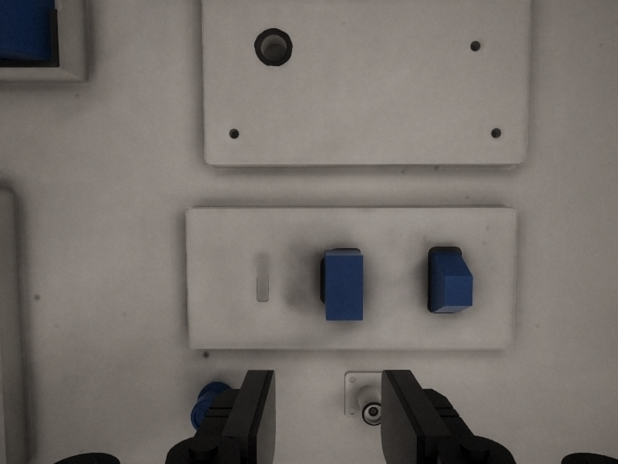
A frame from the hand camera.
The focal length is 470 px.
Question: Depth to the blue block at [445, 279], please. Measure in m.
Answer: 0.150 m or so.

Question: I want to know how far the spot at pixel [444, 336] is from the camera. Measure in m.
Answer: Maybe 0.169 m.

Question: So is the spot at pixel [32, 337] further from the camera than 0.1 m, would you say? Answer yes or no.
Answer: Yes.

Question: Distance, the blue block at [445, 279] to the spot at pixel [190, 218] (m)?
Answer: roughly 0.089 m

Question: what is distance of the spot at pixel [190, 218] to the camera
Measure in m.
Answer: Around 0.166 m.

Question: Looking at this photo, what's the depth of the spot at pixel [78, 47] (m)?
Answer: Roughly 0.163 m from the viewpoint.

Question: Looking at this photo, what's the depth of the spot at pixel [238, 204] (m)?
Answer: About 0.174 m.

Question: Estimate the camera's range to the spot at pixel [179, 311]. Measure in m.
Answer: The camera is 0.177 m from the spot at pixel [179, 311].

